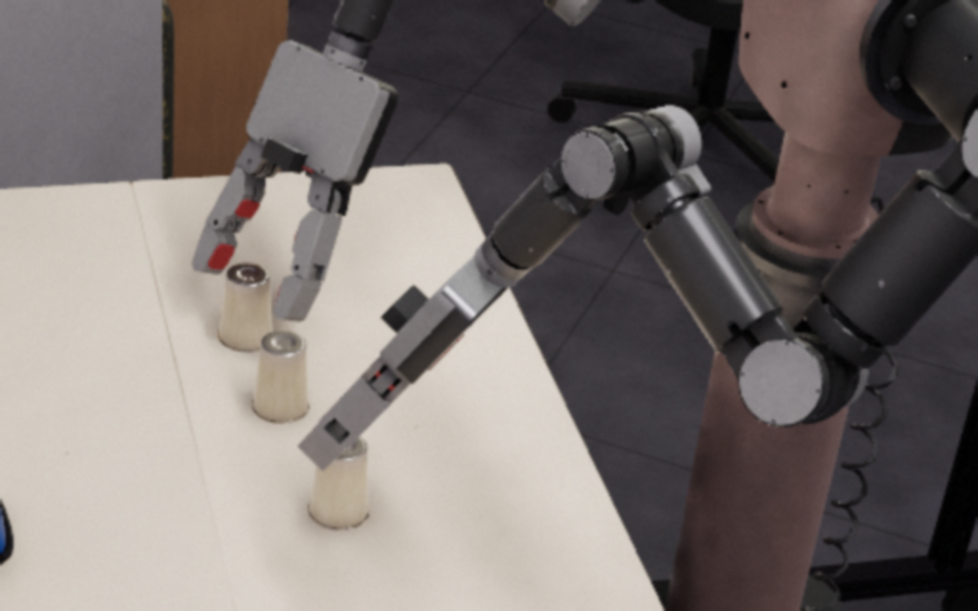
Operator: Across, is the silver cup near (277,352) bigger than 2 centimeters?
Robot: Yes
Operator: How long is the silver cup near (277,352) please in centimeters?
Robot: 10
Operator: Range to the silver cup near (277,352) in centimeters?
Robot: 210
